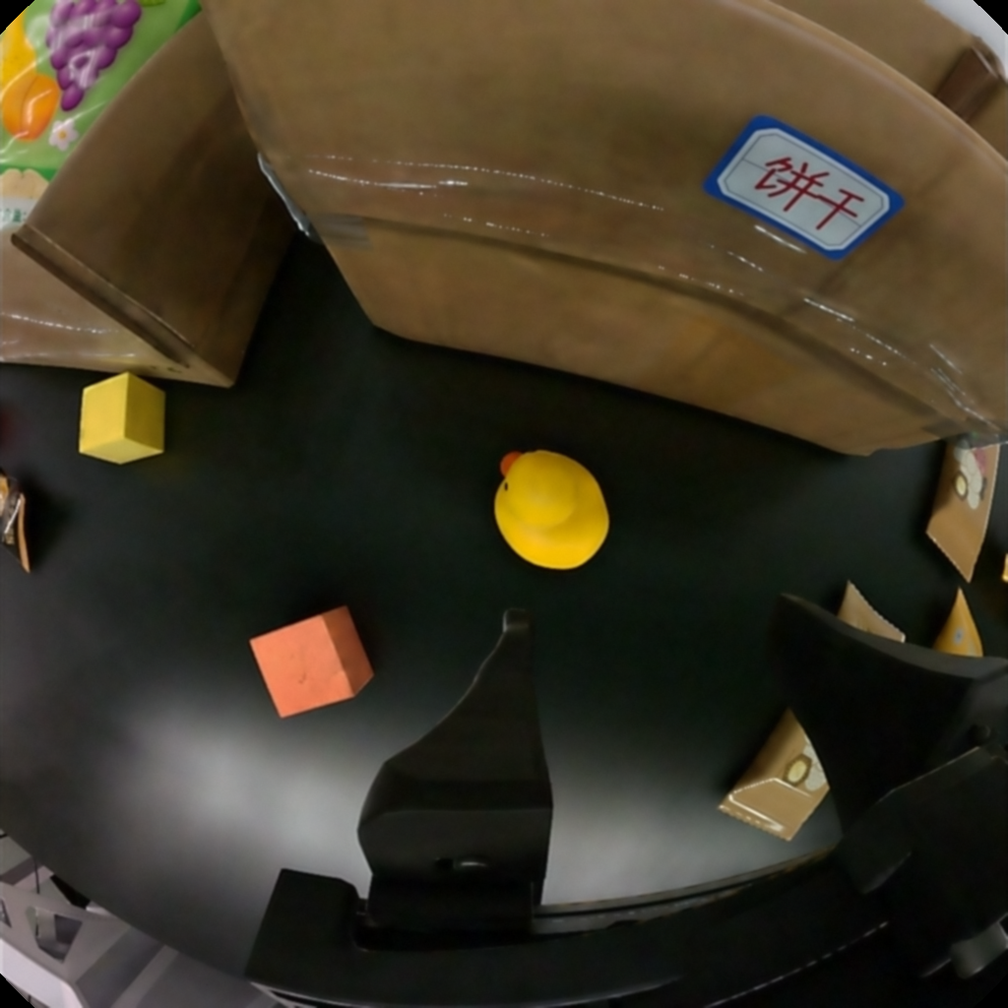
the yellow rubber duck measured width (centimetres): 5
